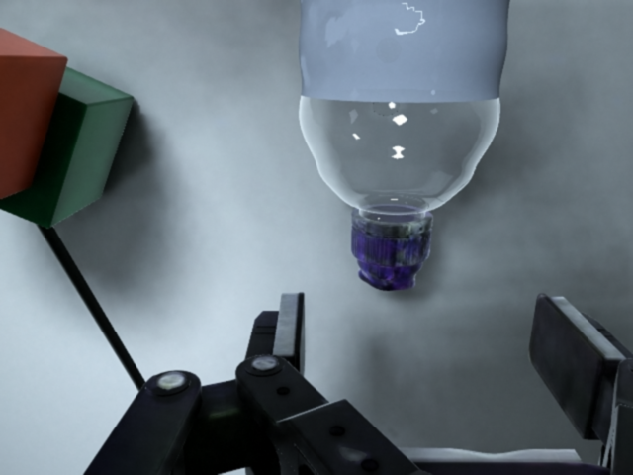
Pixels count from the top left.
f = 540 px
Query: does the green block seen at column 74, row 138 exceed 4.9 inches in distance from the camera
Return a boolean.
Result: true
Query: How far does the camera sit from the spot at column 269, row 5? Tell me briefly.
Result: 8.9 inches, roughly.
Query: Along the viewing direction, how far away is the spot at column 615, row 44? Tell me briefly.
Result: Somewhere near 8.9 inches.
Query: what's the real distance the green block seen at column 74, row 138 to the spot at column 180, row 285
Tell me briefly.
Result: About 3.7 inches apart.
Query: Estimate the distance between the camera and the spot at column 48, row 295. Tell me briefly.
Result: About 10.5 inches.
